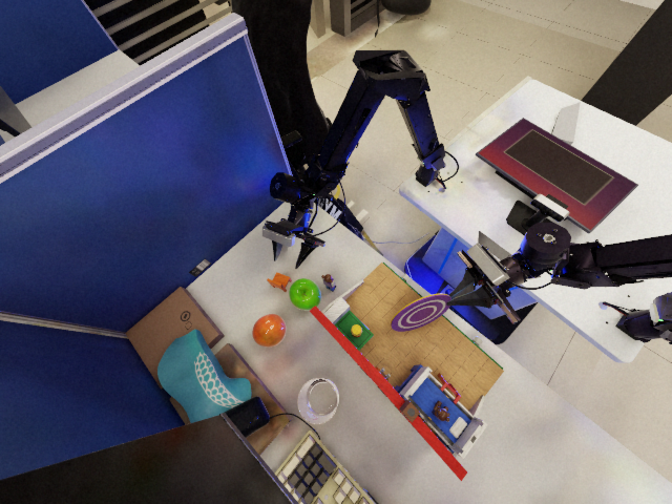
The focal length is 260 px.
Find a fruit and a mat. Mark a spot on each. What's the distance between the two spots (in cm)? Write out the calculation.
Fruit: pixel (271, 332), depth ≈ 58.2 cm
Mat: pixel (419, 311), depth ≈ 51.6 cm
Offset in the image plane ≈ 31.4 cm
Depth offset = 58.2 - 51.6 = 6.6 cm
Total distance = √(offset in the image plane² + depth offset²) = √(31.4² + 6.6²) = 32.1 cm
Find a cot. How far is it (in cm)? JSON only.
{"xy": [469, 432], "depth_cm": 41.9}
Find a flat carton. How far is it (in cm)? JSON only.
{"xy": [163, 320], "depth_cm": 65.5}
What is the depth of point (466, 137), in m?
0.882
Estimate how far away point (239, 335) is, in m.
0.659
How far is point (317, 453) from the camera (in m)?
0.511
